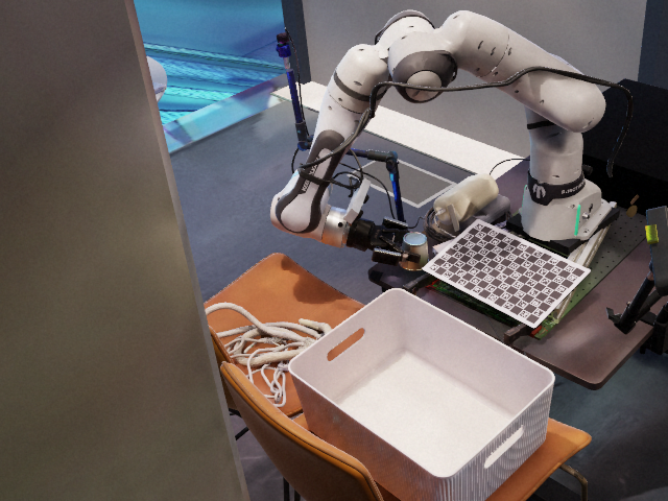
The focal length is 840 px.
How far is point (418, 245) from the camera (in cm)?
185.9
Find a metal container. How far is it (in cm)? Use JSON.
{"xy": [414, 239], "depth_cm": 188.1}
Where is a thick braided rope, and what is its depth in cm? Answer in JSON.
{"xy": [210, 309], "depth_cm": 180.0}
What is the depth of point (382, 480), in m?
1.430
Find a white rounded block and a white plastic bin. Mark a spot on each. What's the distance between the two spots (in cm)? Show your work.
White rounded block: pixel (471, 199), depth ~ 199.6 cm
White plastic bin: pixel (385, 389), depth ~ 163.0 cm
Difference across the image ~ 45.4 cm
Depth difference = 199.6 - 163.0 = 36.6 cm
Distance = sqrt(difference across the image**2 + depth difference**2) = sqrt(45.4**2 + 36.6**2) = 58.3 cm
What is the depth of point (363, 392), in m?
1.629
